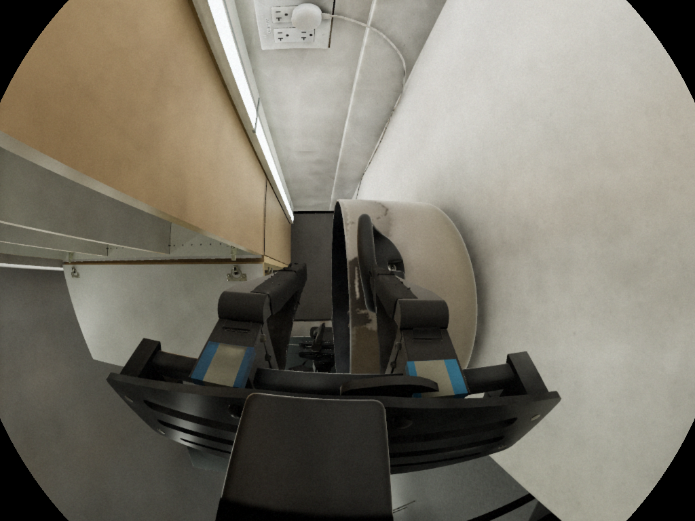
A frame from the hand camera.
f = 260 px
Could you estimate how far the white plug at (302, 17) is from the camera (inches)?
Roughly 10.2 inches from the viewpoint.
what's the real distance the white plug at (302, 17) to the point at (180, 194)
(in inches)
About 11.8 inches, straight-line.
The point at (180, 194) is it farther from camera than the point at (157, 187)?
Yep
